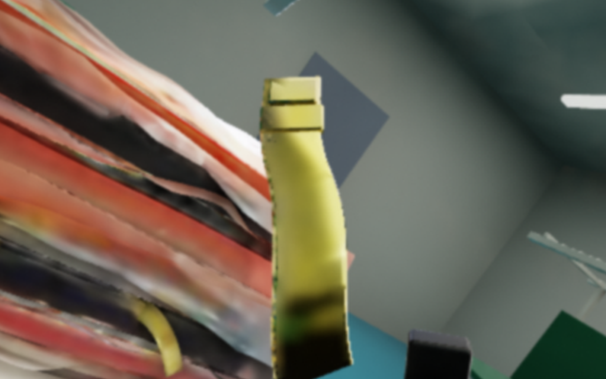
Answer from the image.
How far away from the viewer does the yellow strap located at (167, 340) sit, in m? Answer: 0.405 meters
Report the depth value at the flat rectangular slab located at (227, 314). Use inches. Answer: 16.5 inches
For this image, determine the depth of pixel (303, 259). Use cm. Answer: 9.8 centimeters
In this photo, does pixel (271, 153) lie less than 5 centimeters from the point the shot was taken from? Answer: no
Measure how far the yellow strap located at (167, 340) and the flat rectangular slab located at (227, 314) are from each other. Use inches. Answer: 2.4 inches
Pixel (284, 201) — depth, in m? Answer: 0.107 meters
